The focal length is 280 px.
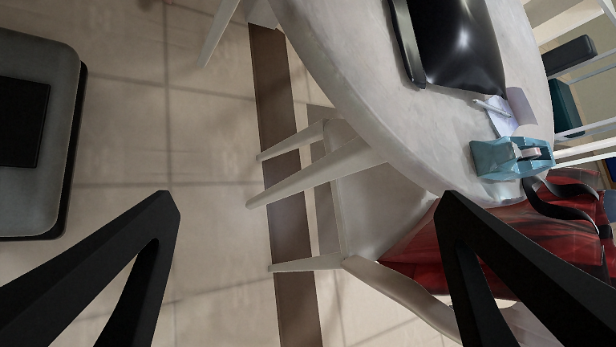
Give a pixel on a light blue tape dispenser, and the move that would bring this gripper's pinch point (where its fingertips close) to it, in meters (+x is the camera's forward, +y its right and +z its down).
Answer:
(494, 159), offset (0.356, 0.300, -0.032)

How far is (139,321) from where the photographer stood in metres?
0.077

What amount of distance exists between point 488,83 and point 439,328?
43.4 centimetres

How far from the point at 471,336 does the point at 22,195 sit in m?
0.810

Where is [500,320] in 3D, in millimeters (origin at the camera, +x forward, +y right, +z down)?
(77, 52, 40)

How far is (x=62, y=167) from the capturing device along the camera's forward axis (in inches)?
25.67

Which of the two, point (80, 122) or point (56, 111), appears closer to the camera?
point (56, 111)

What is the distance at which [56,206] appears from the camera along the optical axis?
0.628 m

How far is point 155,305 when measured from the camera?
0.084 meters

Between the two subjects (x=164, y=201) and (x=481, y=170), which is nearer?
(x=164, y=201)

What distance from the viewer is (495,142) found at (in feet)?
1.507

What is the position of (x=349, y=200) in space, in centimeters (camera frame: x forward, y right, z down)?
(73.4, 10.8, 7.0)

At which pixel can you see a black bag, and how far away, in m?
(451, 54), 0.436 m

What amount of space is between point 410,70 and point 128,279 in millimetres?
428

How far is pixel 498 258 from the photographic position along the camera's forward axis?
6.6 centimetres

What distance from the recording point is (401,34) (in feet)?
1.395

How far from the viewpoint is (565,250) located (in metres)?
0.425

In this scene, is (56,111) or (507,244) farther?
(56,111)
